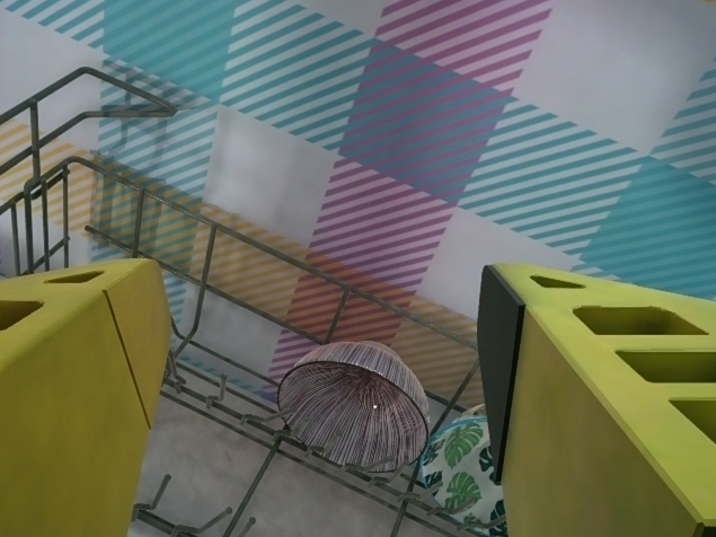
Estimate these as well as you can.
distance camera to the surface at (x=235, y=195) (centimeters): 51.9
the surface at (x=173, y=6) distance from viewpoint (centimeters): 44.1
nearer to lens (the surface at (x=648, y=265) / the surface at (x=477, y=14)): surface at (x=477, y=14)
the surface at (x=36, y=464) vs the surface at (x=619, y=14) nearer camera: surface at (x=36, y=464)
Euclidean the surface at (x=36, y=464)–the surface at (x=477, y=14) (centimeters): 37.1
the surface at (x=619, y=14) / the surface at (x=173, y=6) distance (centimeters): 26.7
